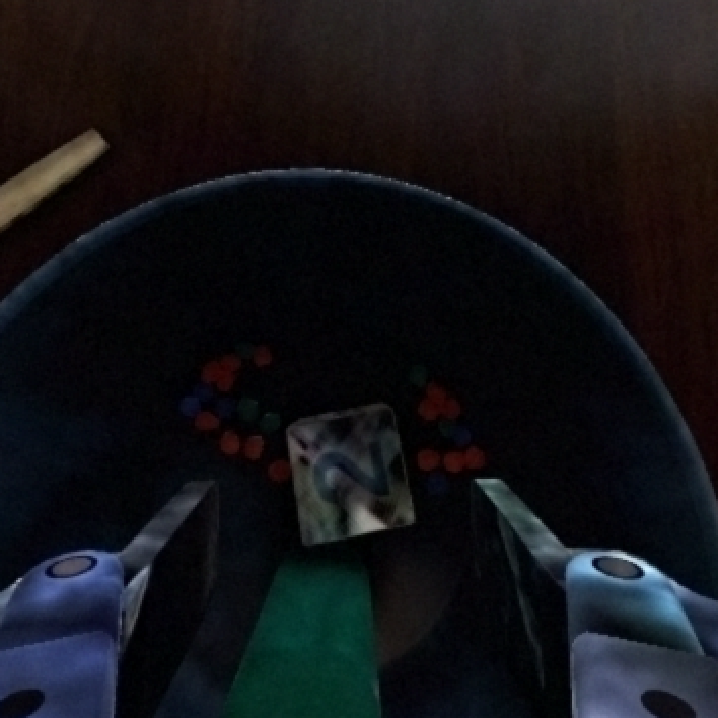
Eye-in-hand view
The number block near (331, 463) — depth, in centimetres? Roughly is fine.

It's about 15 cm away.

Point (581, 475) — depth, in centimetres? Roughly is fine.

It's about 14 cm away.

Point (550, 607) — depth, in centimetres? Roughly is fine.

It's about 7 cm away.

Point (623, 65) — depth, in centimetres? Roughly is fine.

It's about 18 cm away.

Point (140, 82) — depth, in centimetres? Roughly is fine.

It's about 18 cm away.

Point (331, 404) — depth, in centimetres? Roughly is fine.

It's about 18 cm away.

